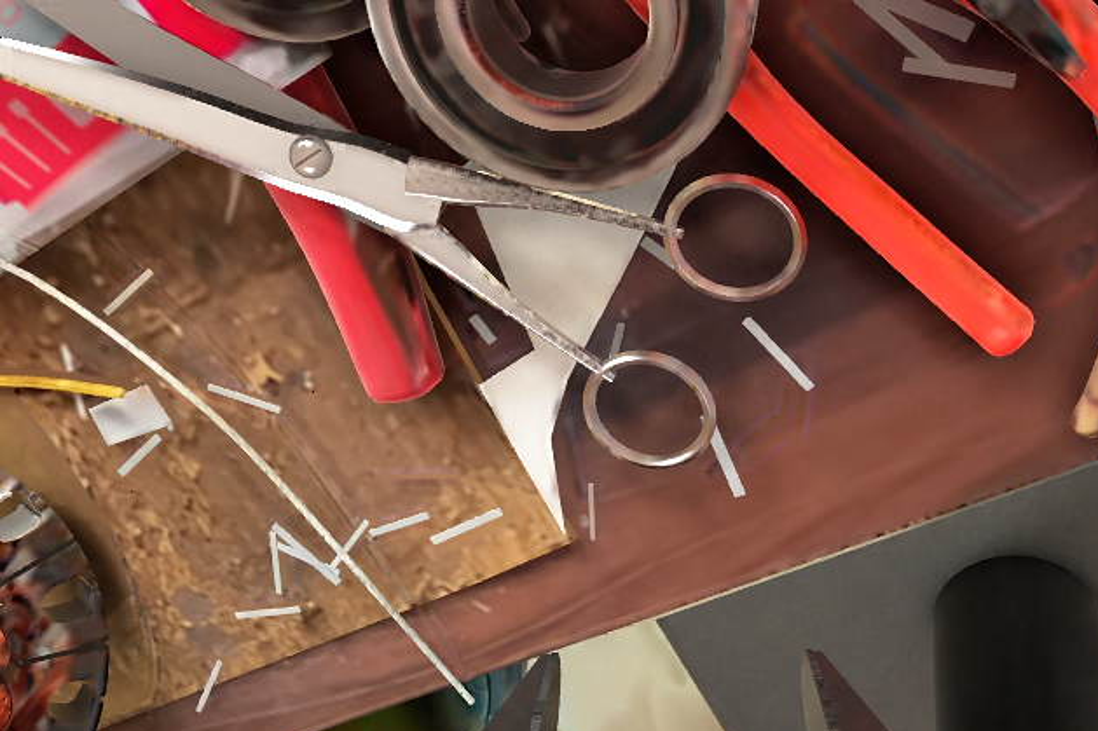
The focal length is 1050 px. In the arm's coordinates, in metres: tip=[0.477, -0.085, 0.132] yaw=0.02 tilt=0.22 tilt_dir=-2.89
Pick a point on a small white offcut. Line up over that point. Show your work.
Small white offcut: at (140, 407)
Going straight down, the gripper lands at: (763, 406)
Gap right in the picture ≈ -0.148 m
Gap up in the picture ≈ -0.012 m
Picture right, in the arm's axes = (cos(yaw), sin(yaw)) = (cos(0.02), sin(0.02)) = (1.000, 0.020)
Picture up, in the arm's axes = (-sin(yaw), cos(yaw)) = (-0.020, 1.000)
Move = gap right * picture right + gap up * picture up = -0.148 * (1.000, 0.020) + (-0.012) * (-0.020, 1.000) = (-0.148, -0.015) m
Target = tip + move = (0.477, -0.085) + (-0.148, -0.015) = (0.329, -0.100) m
Distance to move = sqrt((-0.148)^2 + (-0.015)^2) = 0.149 m
Lined up already (within 0.02 m)? 0.149 >= 0.02, so no
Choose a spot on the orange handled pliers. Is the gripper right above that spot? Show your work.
Orange handled pliers: at (976, 300)
Going straight down, the gripper lands at: (763, 406)
Gap right in the picture ≈ 0.040 m
Gap up in the picture ≈ 0.031 m
Picture right, in the arm's axes = (cos(yaw), sin(yaw)) = (cos(0.02), sin(0.02)) = (1.000, 0.020)
Picture up, in the arm's axes = (-sin(yaw), cos(yaw)) = (-0.020, 1.000)
Move = gap right * picture right + gap up * picture up = 0.040 * (1.000, 0.020) + 0.031 * (-0.020, 1.000) = (0.039, 0.032) m
Target = tip + move = (0.477, -0.085) + (0.039, 0.032) = (0.516, -0.053) m
Distance to move = sqrt(0.039^2 + 0.032^2) = 0.050 m
Lined up (within 0.02 m)? 0.050 >= 0.02, so no
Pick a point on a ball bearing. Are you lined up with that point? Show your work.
Ball bearing: at (599, 131)
Going straight down, the gripper lands at: (763, 406)
Gap right in the picture ≈ -0.027 m
Gap up in the picture ≈ 0.062 m
Picture right, in the arm's axes = (cos(yaw), sin(yaw)) = (cos(0.02), sin(0.02)) = (1.000, 0.020)
Picture up, in the arm's axes = (-sin(yaw), cos(yaw)) = (-0.020, 1.000)
Move = gap right * picture right + gap up * picture up = -0.027 * (1.000, 0.020) + 0.062 * (-0.020, 1.000) = (-0.028, 0.061) m
Target = tip + move = (0.477, -0.085) + (-0.028, 0.061) = (0.449, -0.024) m
Distance to move = sqrt((-0.028)^2 + 0.061^2) = 0.067 m
Lined up (within 0.02 m)? 0.067 >= 0.02, so no
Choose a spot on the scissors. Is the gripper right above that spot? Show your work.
Scissors: at (194, 112)
Going straight down, the gripper lands at: (763, 406)
Gap right in the picture ≈ -0.105 m
Gap up in the picture ≈ 0.061 m
Picture right, in the arm's axes = (cos(yaw), sin(yaw)) = (cos(0.02), sin(0.02)) = (1.000, 0.020)
Picture up, in the arm's axes = (-sin(yaw), cos(yaw)) = (-0.020, 1.000)
Move = gap right * picture right + gap up * picture up = -0.105 * (1.000, 0.020) + 0.061 * (-0.020, 1.000) = (-0.106, 0.059) m
Target = tip + move = (0.477, -0.085) + (-0.106, 0.059) = (0.371, -0.026) m
Distance to move = sqrt((-0.106)^2 + 0.059^2) = 0.121 m
Lined up (within 0.02 m)? 0.121 >= 0.02, so no
